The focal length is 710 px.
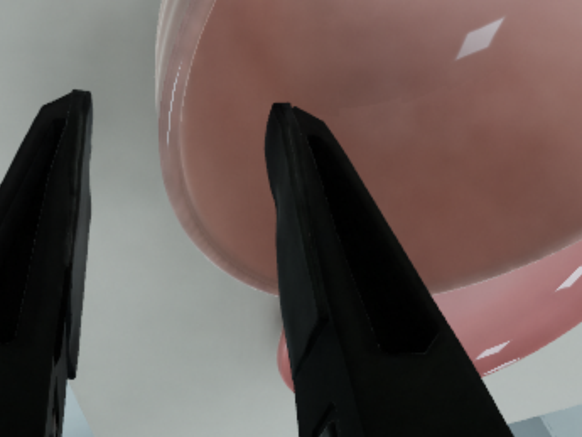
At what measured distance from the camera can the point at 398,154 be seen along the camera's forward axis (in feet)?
0.714

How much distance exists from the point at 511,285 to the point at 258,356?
12.8 cm

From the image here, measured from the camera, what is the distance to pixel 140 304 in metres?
0.288

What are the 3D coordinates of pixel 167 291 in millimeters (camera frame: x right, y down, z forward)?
(-51, 30, 287)

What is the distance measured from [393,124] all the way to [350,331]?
0.467ft

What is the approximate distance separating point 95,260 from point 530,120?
0.150 meters

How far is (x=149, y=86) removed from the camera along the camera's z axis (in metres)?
0.207

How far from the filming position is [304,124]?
0.384 ft

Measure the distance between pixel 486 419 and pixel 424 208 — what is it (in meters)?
0.138

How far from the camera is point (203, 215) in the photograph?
153mm

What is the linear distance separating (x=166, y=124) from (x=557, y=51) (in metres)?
0.132

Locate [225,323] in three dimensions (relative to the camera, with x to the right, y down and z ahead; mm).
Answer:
(-30, 48, 321)

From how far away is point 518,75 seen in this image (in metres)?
0.216

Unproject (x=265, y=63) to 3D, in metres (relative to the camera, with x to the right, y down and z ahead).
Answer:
(-0.008, -0.042, 0.195)

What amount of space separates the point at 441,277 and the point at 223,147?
0.070 metres

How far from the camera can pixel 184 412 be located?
0.376m

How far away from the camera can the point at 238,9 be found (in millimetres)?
181

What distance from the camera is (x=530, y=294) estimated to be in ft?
1.264
